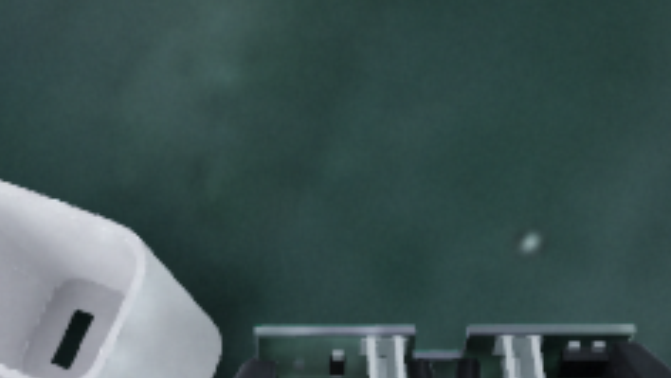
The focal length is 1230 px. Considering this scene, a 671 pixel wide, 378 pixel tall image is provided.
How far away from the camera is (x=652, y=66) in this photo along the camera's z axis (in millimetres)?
255

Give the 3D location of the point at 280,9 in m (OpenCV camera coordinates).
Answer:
(-0.012, -0.039, 0.274)

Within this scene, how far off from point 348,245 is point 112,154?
5.7cm

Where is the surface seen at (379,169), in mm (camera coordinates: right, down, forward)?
(9, -4, 256)

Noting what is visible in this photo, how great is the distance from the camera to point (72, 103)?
0.897 feet

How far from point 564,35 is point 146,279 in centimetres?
11.1

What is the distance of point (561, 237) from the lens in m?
0.24

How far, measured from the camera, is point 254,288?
251 millimetres

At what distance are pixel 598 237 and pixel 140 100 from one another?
102mm

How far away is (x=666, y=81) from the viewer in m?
0.25

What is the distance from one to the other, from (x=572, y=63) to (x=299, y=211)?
2.52 inches

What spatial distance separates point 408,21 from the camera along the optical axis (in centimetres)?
26.7

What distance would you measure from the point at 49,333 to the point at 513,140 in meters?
0.10

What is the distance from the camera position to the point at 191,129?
0.27 m

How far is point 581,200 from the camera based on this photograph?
247mm

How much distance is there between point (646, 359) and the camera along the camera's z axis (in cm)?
11.8

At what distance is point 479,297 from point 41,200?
0.290 ft

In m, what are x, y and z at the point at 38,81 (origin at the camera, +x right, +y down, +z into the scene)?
(-0.067, -0.024, 0.277)
